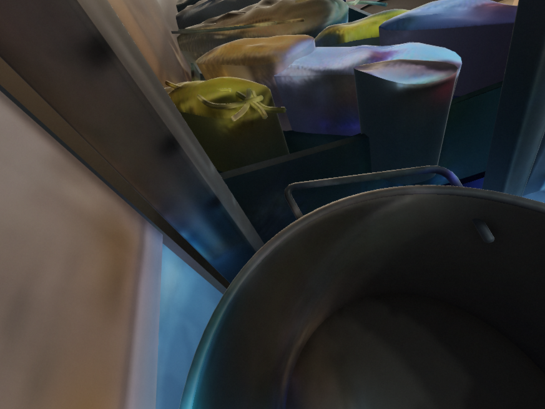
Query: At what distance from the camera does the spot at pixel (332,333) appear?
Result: Around 26.3 cm
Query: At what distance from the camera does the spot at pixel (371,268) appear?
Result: Around 22.8 cm
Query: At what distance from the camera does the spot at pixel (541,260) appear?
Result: Around 14.9 cm
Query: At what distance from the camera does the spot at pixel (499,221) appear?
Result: Around 14.8 cm
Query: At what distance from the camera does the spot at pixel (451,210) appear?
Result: Around 15.8 cm
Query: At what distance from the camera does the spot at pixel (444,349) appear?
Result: Around 23.1 cm
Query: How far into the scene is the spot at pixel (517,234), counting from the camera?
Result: Around 14.7 cm
